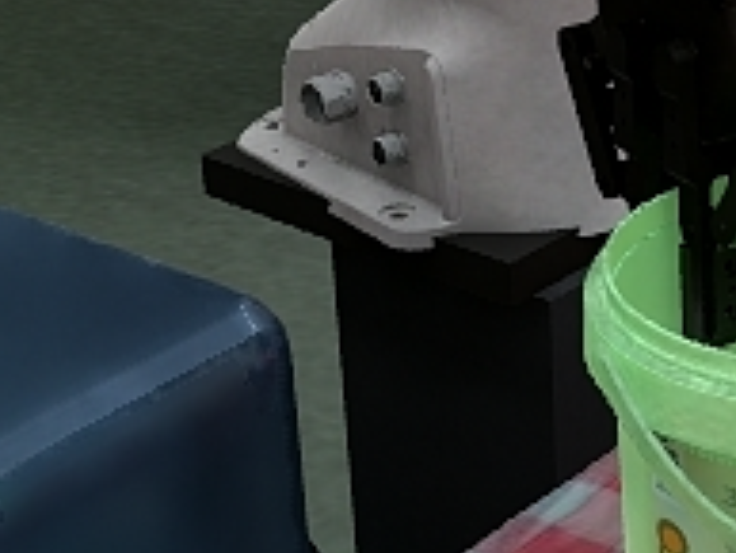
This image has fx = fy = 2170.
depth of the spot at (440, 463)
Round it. around 1.06 m
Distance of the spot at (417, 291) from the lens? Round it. around 1.02 m
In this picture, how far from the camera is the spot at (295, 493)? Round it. around 0.94 m
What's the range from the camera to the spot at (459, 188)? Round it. around 0.97 m
